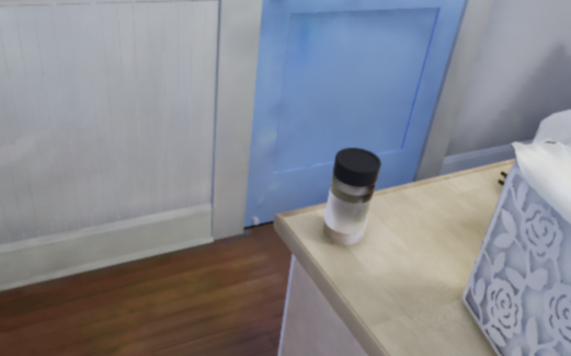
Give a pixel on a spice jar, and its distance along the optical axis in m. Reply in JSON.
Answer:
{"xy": [343, 226], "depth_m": 0.545}

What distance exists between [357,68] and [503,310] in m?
1.45

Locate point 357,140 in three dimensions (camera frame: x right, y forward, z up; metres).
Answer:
(0.278, 2.001, 0.145)

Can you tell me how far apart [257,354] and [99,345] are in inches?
17.82

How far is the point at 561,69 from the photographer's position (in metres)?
2.34

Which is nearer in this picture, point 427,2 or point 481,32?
point 427,2

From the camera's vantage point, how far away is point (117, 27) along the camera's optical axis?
1.35 m

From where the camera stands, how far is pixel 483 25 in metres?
1.94

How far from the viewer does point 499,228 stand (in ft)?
1.48

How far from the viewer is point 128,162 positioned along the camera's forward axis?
1.58m

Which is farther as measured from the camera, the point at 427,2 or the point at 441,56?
the point at 441,56

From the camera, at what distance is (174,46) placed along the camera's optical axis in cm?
144.8

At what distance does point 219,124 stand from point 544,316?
133.2cm

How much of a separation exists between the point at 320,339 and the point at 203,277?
1.23 m

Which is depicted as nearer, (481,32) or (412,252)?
(412,252)

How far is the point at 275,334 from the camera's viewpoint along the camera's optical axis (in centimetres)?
157.0

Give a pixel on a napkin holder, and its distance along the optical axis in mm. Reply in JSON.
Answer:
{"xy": [537, 278], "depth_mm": 403}

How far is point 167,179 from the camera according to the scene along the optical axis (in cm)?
168.2

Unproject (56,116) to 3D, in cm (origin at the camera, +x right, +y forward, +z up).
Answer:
(-63.5, 139.9, 17.0)
